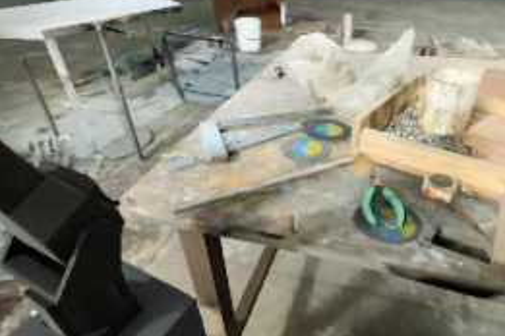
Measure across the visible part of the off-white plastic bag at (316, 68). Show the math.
Real span ≈ 12.2 cm
Opposite edges: (301, 84), (340, 46)
Span in pixels = √((340 − 301)² + (84 − 46)²) = 54 px
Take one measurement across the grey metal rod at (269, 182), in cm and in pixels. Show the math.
Real span ≈ 31.1 cm
Opposite edges: (174, 209), (355, 158)
Span in pixels = √((355 − 174)² + (209 − 158)²) = 188 px
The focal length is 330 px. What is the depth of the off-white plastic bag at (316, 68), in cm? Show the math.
Distance from the camera = focal length × real span / span in pixels = 330 × 12.2 / 54 = 74.6 cm
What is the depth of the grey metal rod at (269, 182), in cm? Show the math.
Distance from the camera = focal length × real span / span in pixels = 330 × 31.1 / 188 = 54.6 cm
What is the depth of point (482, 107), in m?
0.723
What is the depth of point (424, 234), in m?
0.443
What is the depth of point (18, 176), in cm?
22.3
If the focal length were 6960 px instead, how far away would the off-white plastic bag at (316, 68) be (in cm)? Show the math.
Distance from the camera = focal length × real span / span in pixels = 6960 × 12.2 / 54 = 1572.4 cm
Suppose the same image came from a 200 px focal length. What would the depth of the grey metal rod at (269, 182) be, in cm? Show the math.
Distance from the camera = focal length × real span / span in pixels = 200 × 31.1 / 188 = 33.1 cm
